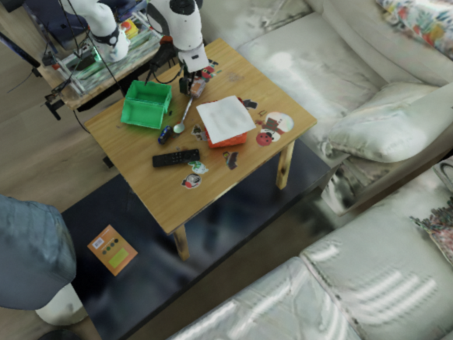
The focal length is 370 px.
the green lunch box at x=153, y=108 vs the flowered pillow at x=423, y=8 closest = green lunch box
